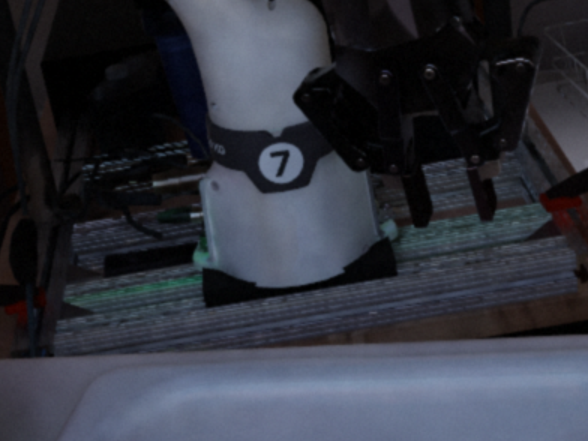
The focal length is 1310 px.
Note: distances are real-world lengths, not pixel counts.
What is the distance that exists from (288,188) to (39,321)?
26.7 centimetres

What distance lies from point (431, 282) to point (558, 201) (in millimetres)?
159

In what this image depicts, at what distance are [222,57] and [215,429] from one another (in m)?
0.305

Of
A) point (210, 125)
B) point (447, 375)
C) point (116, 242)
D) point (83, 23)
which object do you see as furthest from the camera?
point (83, 23)

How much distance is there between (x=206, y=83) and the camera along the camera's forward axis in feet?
3.566

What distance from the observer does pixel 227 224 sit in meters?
1.133

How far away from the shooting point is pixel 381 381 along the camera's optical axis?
0.896 m

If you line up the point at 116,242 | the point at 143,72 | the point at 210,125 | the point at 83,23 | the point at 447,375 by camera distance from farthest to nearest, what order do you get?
the point at 83,23 > the point at 143,72 > the point at 116,242 > the point at 210,125 > the point at 447,375

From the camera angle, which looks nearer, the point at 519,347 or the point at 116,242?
the point at 519,347

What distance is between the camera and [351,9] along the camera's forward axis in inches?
25.64

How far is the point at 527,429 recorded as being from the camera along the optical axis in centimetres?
88.3

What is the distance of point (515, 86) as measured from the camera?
0.673m

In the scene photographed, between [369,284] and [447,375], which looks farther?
[369,284]

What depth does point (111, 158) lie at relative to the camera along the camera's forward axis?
4.811ft

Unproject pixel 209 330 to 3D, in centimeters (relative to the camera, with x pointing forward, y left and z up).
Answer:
(112.0, 7.2, -9.4)

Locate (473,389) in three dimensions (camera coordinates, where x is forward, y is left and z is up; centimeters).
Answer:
(88.1, -12.1, -11.4)

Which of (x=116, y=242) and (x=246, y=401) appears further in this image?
(x=116, y=242)

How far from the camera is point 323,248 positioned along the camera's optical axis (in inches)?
44.00

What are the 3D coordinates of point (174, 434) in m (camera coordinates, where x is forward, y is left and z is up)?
(0.927, 0.084, -0.151)

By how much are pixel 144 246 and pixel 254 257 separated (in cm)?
22.3

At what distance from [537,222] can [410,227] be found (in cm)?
11.8

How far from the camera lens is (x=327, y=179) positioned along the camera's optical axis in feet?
3.636

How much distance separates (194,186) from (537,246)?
1.033 feet
